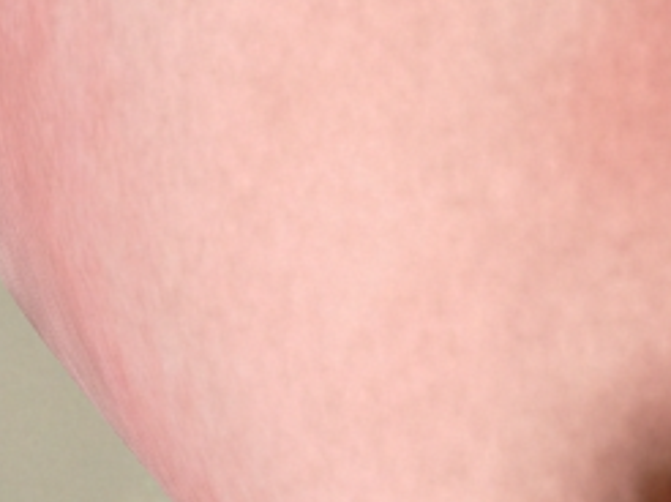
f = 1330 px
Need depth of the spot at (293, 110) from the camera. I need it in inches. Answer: It's 2.6 in away.
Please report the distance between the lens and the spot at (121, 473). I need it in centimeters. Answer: 44.8 cm from the camera.
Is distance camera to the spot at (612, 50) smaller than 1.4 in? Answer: no
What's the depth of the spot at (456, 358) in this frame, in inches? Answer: Depth: 2.5 in.
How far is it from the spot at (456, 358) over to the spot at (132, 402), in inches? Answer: My estimate is 1.1 in.
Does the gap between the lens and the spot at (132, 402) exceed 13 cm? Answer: no
